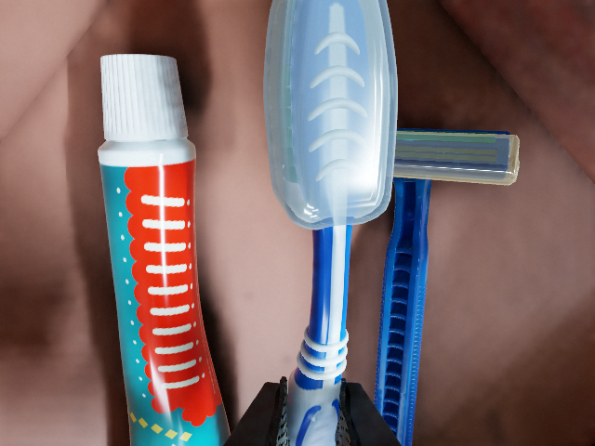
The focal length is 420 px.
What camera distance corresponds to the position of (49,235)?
10.9 cm

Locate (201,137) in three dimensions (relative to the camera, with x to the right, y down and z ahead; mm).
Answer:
(-24, -21, 103)

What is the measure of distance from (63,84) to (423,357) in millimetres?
119

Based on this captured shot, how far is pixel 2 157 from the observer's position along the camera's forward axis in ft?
0.339

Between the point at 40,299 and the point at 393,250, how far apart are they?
3.77 inches

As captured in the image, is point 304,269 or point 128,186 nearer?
point 128,186

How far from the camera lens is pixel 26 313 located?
11.5 centimetres

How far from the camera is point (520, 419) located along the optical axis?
128mm

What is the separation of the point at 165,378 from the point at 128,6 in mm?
87

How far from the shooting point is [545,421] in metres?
0.128

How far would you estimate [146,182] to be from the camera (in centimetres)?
8.6

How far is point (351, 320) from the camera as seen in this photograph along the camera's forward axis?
118mm

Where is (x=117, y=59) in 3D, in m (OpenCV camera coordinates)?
(-0.036, -0.032, 0.082)

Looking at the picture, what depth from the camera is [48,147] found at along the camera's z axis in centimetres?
10.3

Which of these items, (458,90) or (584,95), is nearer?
(584,95)

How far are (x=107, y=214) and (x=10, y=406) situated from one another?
0.077 metres
